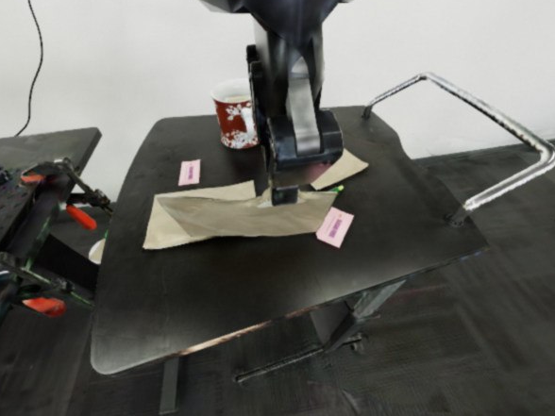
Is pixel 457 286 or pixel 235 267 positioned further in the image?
pixel 457 286

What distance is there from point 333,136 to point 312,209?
14.6 centimetres

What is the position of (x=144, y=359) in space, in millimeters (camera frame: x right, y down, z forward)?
(-137, 156, 223)

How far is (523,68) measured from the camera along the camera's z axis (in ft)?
4.529

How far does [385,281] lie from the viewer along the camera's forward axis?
0.278m

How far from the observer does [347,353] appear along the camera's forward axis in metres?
1.075

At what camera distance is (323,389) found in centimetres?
98.9

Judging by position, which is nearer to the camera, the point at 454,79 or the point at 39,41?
the point at 39,41

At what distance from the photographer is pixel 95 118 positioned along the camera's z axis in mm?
1082

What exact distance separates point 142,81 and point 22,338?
1.434 metres

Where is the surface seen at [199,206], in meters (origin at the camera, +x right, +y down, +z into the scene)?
(-0.076, -0.002, 0.216)

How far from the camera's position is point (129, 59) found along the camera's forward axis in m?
0.942

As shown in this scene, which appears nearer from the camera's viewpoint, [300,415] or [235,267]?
[235,267]

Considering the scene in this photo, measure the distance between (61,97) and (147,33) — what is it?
505 mm

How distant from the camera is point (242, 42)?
98.9cm

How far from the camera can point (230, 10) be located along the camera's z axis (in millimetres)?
82

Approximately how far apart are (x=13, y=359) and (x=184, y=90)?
1.561 meters
